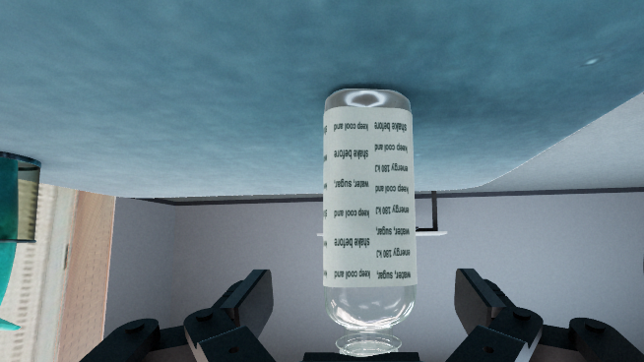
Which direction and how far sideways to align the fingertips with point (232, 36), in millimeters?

left: 64

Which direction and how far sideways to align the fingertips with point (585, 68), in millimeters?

right: 129

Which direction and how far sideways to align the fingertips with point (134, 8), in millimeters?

left: 97

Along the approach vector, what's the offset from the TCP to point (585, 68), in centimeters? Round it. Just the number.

6

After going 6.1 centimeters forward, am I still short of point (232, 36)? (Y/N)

N

